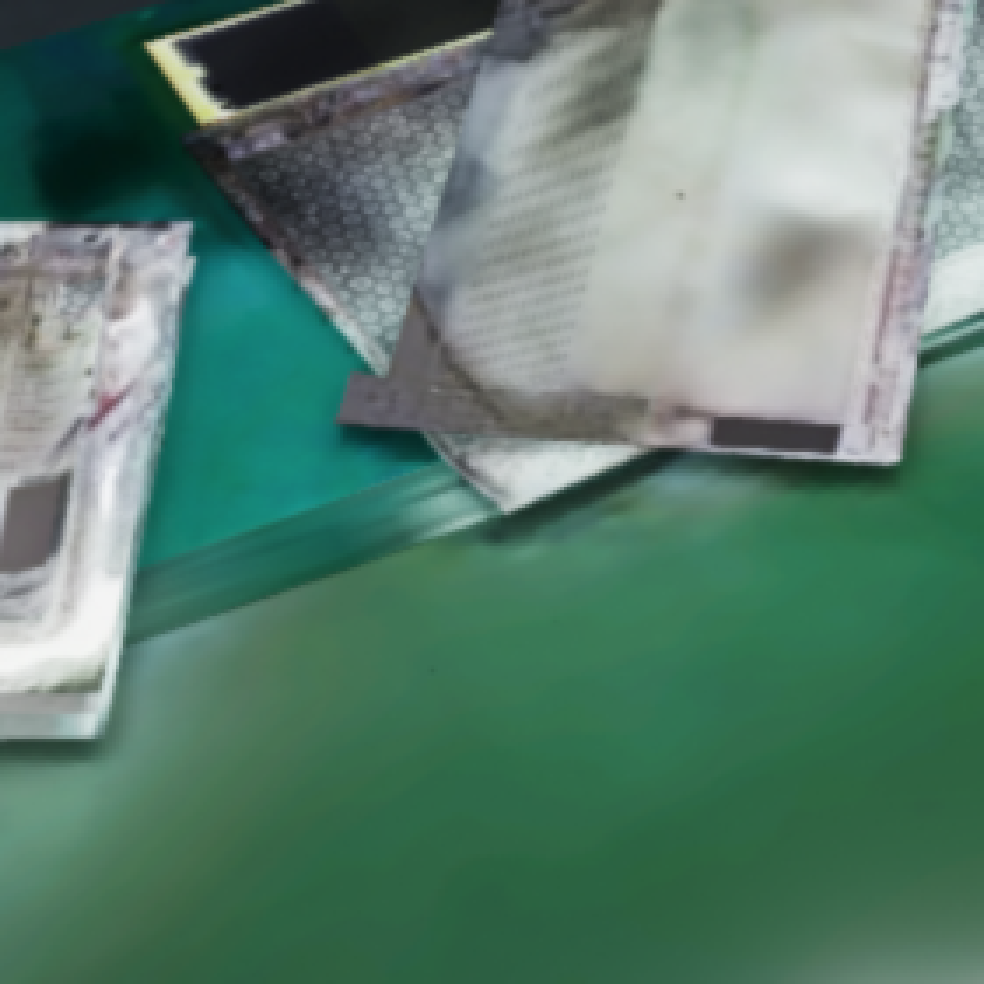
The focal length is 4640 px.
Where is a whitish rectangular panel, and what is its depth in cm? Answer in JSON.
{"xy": [684, 222], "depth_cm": 197.1}
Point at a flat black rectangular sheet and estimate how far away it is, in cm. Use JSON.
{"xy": [313, 43], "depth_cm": 207.1}
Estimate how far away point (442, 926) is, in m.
1.660
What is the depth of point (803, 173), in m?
2.000
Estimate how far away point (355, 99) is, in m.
2.040
